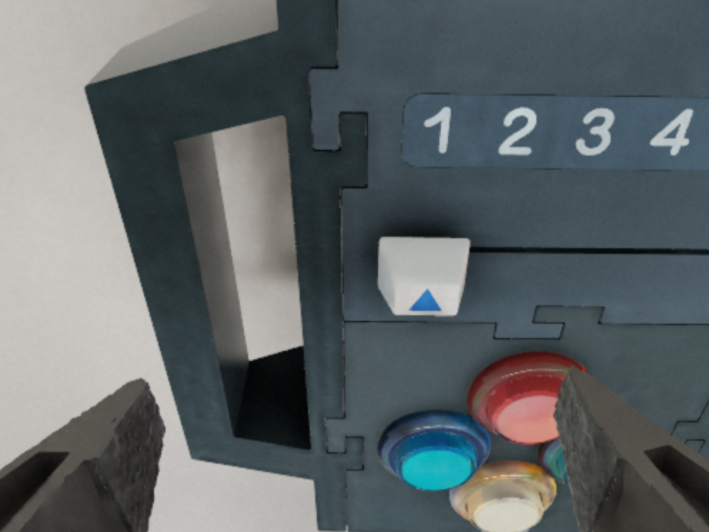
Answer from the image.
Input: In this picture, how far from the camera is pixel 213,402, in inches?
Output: 6.6 in
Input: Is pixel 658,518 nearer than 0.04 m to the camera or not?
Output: No
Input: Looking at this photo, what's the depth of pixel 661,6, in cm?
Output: 10.1 cm
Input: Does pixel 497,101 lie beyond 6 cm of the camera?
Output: Yes
